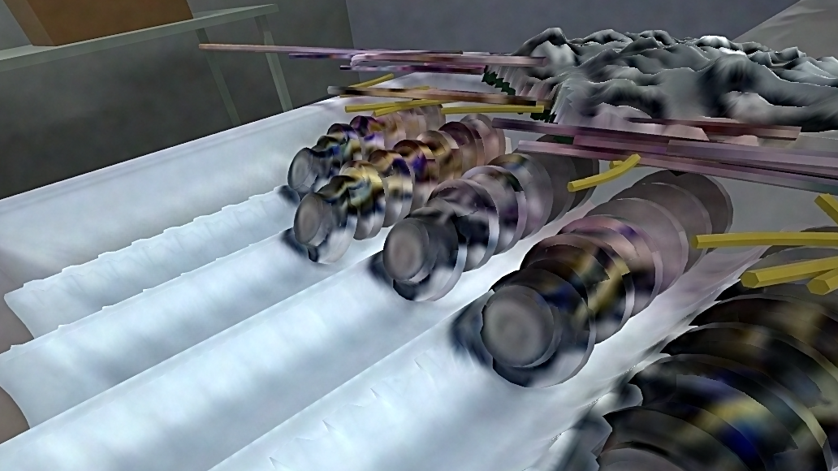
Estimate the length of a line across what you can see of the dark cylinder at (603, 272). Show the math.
Real size ≈ 2.4 cm
Edges: (562, 227), (639, 312)
Size in pixels = √((639 - 562)² + (312 - 227)²) = 115 px
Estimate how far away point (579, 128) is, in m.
0.083
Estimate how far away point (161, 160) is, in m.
0.126
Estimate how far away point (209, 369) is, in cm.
8.2
